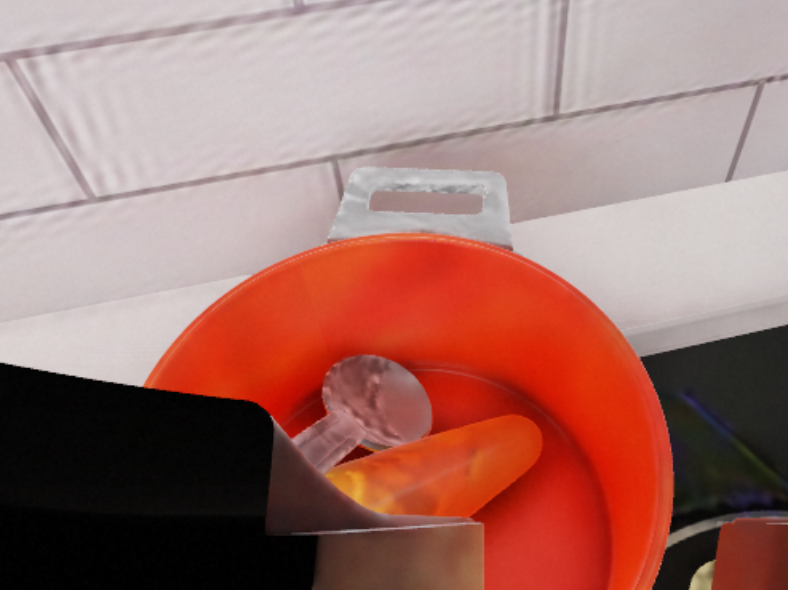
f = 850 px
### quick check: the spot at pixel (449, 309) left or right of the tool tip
Left for the spot at pixel (449, 309).

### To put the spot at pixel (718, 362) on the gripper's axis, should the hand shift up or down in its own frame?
You'd move down.

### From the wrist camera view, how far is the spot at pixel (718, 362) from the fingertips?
The gap is 10 centimeters.

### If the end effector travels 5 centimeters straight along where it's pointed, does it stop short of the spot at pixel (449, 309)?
Yes

